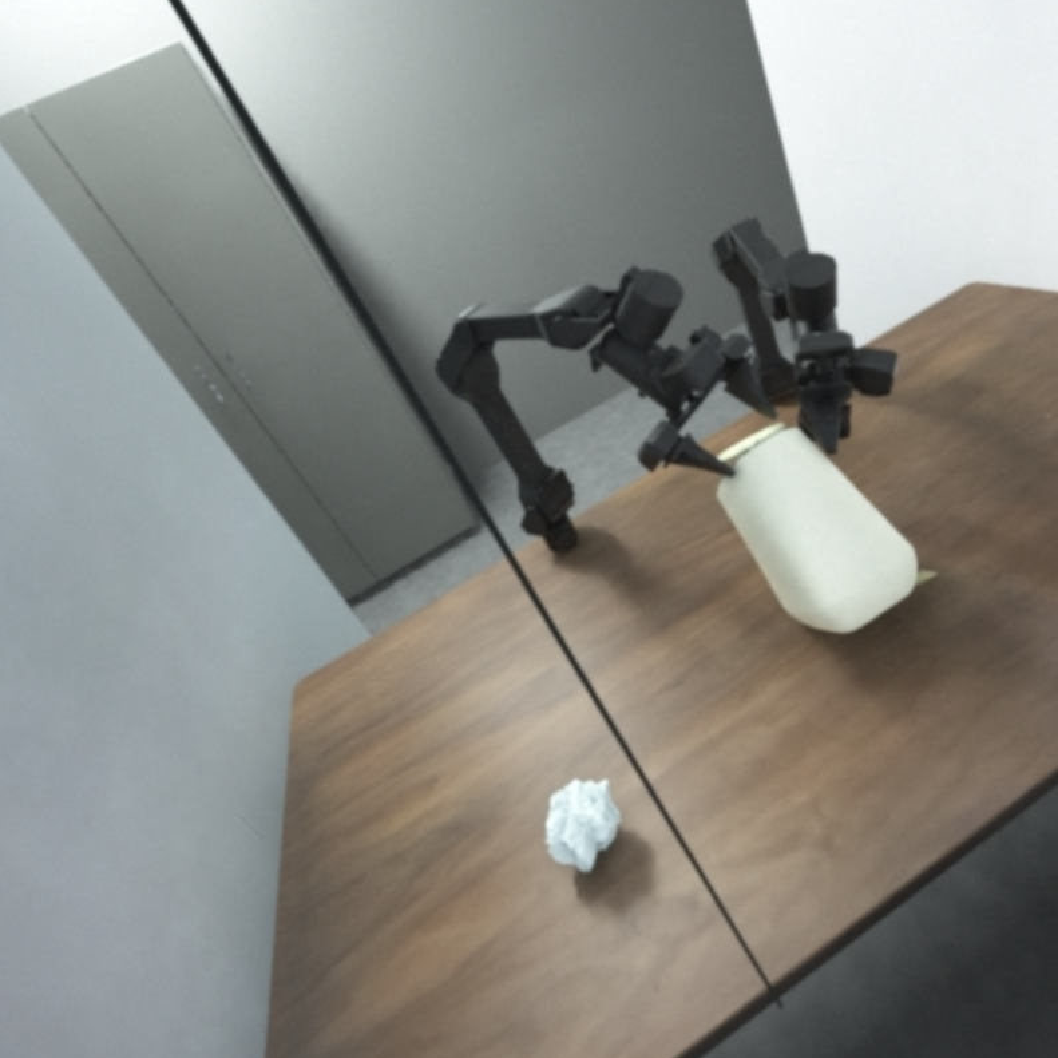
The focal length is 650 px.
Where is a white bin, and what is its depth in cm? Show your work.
Position in the image: (808, 554)
Opposite edges: (730, 449), (880, 612)
Span in the image = sqrt((880 - 730)^2 + (612 - 449)^2) = 222 px
Real span: about 22.9 cm
Depth = focal length * real span / span in the image = 650 * 22.9 / 222 = 67.0 cm
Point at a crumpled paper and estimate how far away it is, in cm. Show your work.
Position in the image: (587, 817)
Opposite edges: (547, 823), (616, 827)
Span in the image = sqrt((616 - 547)^2 + (827 - 823)^2) = 69 px
Real span: about 6.7 cm
Depth = focal length * real span / span in the image = 650 * 6.7 / 69 = 63.1 cm
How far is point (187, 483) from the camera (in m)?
1.113
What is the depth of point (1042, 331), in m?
1.069
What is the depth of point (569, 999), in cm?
55.2
